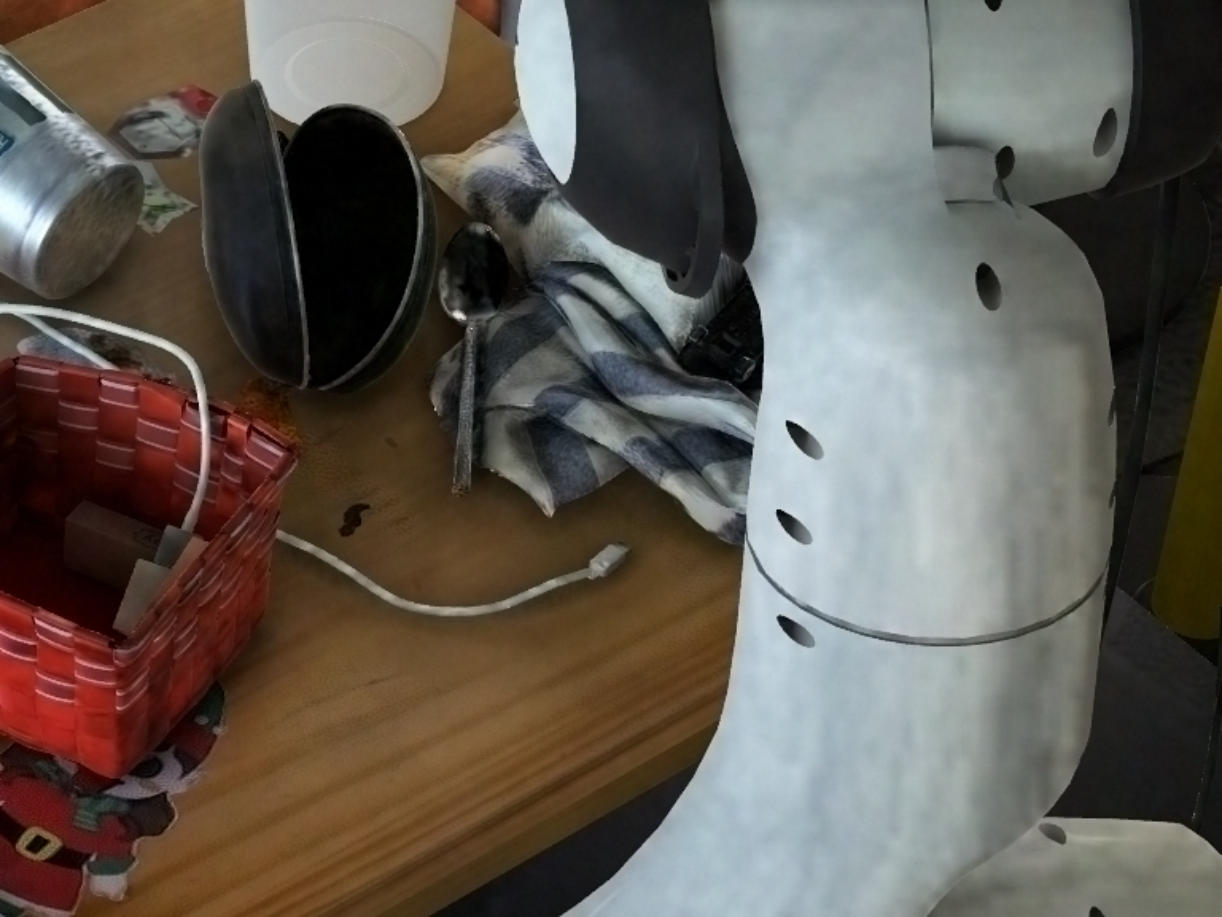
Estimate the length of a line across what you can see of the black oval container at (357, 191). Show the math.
Actual size ≈ 9.7 cm
Edges: (202, 237), (437, 237)
Apparent size = 437 - 202 = 235 px
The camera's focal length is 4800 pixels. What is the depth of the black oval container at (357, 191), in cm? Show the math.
Depth = focal length · actual size / apparent size = 4800 · 9.7 / 235 = 198.1 cm
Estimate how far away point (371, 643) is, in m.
1.881
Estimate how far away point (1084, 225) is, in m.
3.538
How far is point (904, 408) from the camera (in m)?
1.365
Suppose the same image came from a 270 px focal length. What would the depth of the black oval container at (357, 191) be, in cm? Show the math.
Depth = focal length · actual size / apparent size = 270 · 9.7 / 235 = 11.1 cm
